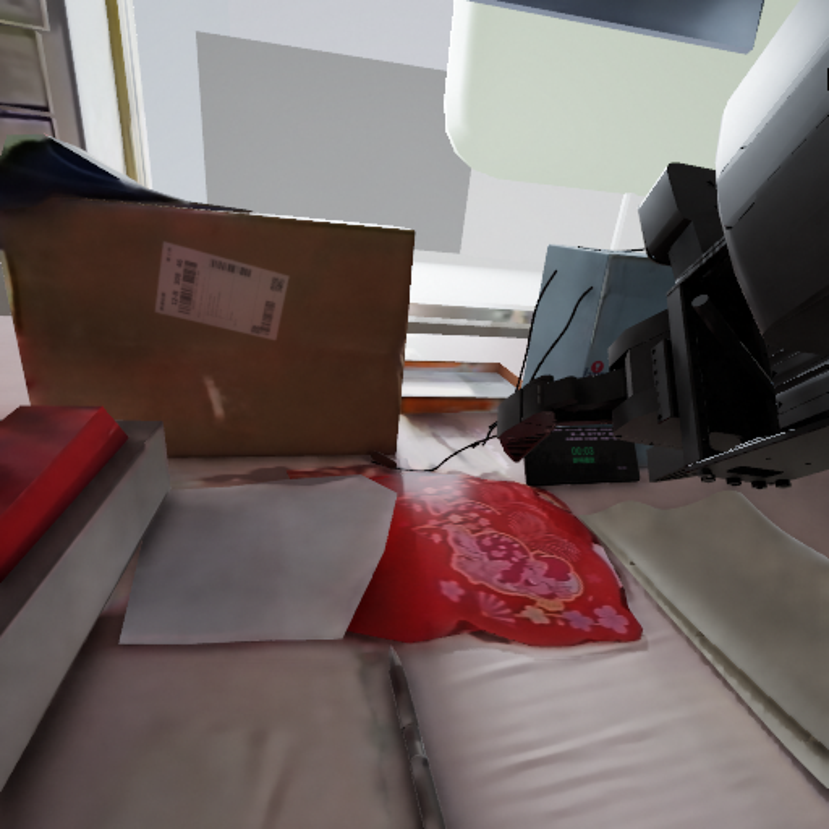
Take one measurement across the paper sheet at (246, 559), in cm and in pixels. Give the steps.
Physical span ≈ 19.7 cm
Edge pixels: (138, 564), (381, 555)
Span in the image = √((381 − 138)² + (564 − 555)²) = 243 px
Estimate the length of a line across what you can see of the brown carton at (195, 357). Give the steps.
Physical span ≈ 27.1 cm
Edge pixels: (187, 457), (209, 210)
Span in the image = √((209 − 187)² + (457 − 210)²) = 248 px
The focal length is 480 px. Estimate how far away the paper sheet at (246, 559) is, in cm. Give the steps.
Distance = focal length × physical span ÷ span in the image = 480 × 19.7 ÷ 243 = 38.9 cm
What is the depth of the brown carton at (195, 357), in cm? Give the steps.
Distance = focal length × physical span ÷ span in the image = 480 × 27.1 ÷ 248 = 52.5 cm
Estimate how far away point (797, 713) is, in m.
0.313
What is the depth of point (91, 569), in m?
0.317
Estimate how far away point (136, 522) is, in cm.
39.2
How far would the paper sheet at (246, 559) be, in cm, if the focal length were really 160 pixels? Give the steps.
Distance = focal length × physical span ÷ span in the image = 160 × 19.7 ÷ 243 = 13.0 cm
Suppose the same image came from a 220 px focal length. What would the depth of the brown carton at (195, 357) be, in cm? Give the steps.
Distance = focal length × physical span ÷ span in the image = 220 × 27.1 ÷ 248 = 24.0 cm
